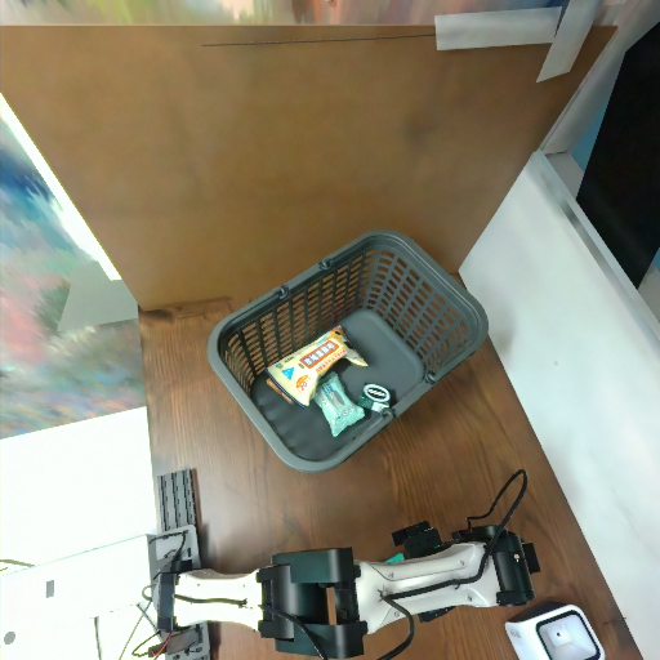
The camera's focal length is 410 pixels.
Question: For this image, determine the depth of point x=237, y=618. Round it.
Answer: ~0.49 m

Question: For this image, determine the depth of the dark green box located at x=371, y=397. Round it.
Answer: ~0.85 m

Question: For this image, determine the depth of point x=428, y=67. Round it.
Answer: ~0.59 m

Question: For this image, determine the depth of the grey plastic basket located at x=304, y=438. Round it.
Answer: ~0.85 m

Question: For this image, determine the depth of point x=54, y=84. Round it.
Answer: ~0.51 m

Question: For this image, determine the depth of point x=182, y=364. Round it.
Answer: ~0.93 m

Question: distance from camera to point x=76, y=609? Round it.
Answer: ~1.11 m

